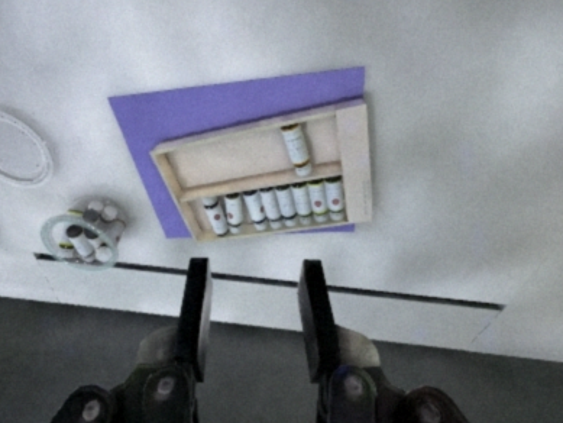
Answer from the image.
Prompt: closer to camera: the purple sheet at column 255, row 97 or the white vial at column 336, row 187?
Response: purple sheet

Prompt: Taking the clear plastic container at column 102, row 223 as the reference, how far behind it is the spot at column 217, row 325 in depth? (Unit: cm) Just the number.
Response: 28.8

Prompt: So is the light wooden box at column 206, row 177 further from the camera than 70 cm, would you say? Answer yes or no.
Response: No

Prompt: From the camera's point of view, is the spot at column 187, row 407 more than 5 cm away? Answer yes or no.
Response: Yes

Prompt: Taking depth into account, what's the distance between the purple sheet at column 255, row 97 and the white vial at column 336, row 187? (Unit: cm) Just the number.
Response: 16.6

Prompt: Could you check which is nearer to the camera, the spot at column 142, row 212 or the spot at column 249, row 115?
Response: spot at column 249, row 115

